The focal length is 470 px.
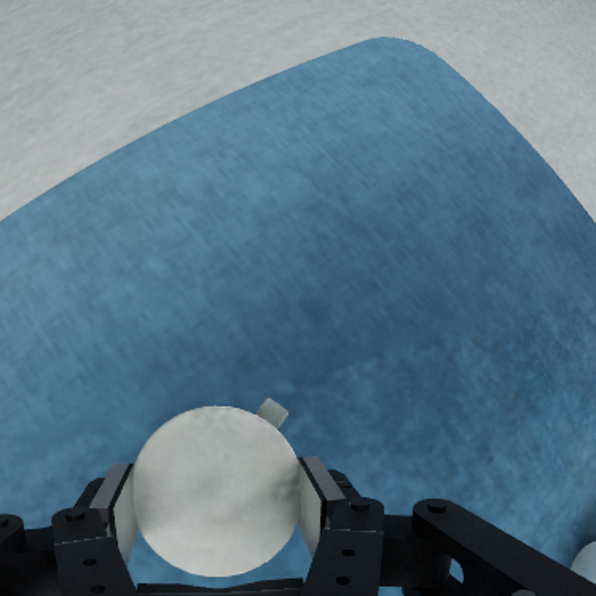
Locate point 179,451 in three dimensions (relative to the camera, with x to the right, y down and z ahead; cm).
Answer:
(-3.6, 4.7, 13.5)

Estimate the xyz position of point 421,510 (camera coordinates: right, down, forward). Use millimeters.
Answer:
(31, 49, 101)

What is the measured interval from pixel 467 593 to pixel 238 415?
0.284 ft

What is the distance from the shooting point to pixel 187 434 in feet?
0.452

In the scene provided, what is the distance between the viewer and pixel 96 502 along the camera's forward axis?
0.339 feet

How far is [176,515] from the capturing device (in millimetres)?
129

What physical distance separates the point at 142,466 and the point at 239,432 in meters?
0.032

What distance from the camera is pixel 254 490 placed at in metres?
0.135

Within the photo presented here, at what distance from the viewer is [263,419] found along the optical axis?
14.4 cm

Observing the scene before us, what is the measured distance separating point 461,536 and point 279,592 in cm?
4.2

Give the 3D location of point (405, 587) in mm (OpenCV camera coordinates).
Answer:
(29, 68, 97)

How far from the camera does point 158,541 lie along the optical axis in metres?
0.125

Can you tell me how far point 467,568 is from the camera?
0.082 metres

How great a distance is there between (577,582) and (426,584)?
41 mm

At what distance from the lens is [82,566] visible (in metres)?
0.065

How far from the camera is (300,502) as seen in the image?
0.448 ft
